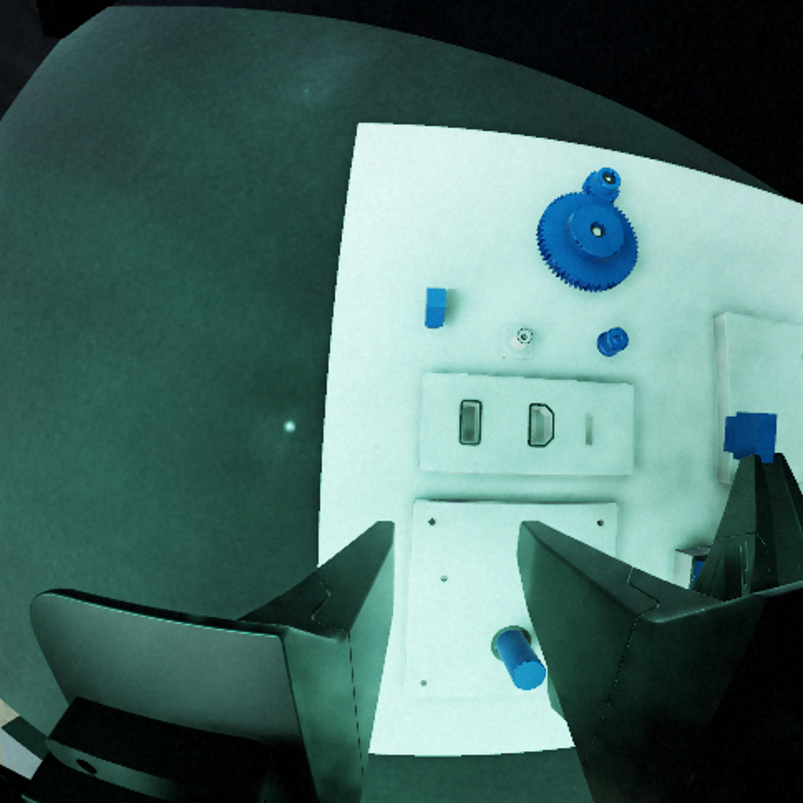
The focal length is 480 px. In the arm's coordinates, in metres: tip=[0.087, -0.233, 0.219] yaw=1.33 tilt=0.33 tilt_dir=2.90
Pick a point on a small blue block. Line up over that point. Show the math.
Small blue block: at (760, 433)
Where the gripper would land: (428, 492)
Offset right in the image ≈ 0.136 m
Offset up in the image ≈ 0.026 m
Image right, in the arm's axes = (cos(yaw), sin(yaw)) = (cos(1.33), sin(1.33)) = (0.238, 0.971)
Image up, in the arm's axes = (-sin(yaw), cos(yaw)) = (-0.971, 0.238)
Move = offset right × image right + offset up × image up = 0.136 × (0.238, 0.971) + 0.026 × (-0.971, 0.238) = (0.007, 0.138) m
New position = tip + move = (0.087, -0.233) + (0.007, 0.138) = (0.094, -0.095) m
Distance to move = √(0.007² + 0.138²) = 0.138 m
Lined up to begin with (within 0.02 m)? 0.138 ≥ 0.02, so no
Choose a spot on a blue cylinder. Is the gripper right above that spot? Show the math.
Blue cylinder: at (520, 671)
Where the gripper would land: (428, 492)
Offset right in the image ≈ 0.040 m
Offset up in the image ≈ -0.079 m
Image right, in the arm's axes = (cos(yaw), sin(yaw)) = (cos(1.33), sin(1.33)) = (0.238, 0.971)
Image up, in the arm's axes = (-sin(yaw), cos(yaw)) = (-0.971, 0.238)
Move = offset right × image right + offset up × image up = 0.040 × (0.238, 0.971) + (-0.079) × (-0.971, 0.238) = (0.086, 0.020) m
New position = tip + move = (0.087, -0.233) + (0.086, 0.020) = (0.173, -0.213) m
Distance to move = √(0.086² + 0.020²) = 0.088 m
Lined up (within 0.02 m)? 0.088 ≥ 0.02, so no
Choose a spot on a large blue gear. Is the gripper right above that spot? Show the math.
Large blue gear: at (596, 256)
Where the gripper would land: (428, 492)
Offset right in the image ≈ 0.090 m
Offset up in the image ≈ 0.127 m
Image right, in the arm's axes = (cos(yaw), sin(yaw)) = (cos(1.33), sin(1.33)) = (0.238, 0.971)
Image up, in the arm's axes = (-sin(yaw), cos(yaw)) = (-0.971, 0.238)
Move = offset right × image right + offset up × image up = 0.090 × (0.238, 0.971) + 0.127 × (-0.971, 0.238) = (-0.102, 0.118) m
New position = tip + move = (0.087, -0.233) + (-0.102, 0.118) = (-0.015, -0.115) m
Distance to move = √((-0.102)² + 0.118²) = 0.156 m
Lined up (within 0.02 m)? 0.156 ≥ 0.02, so no
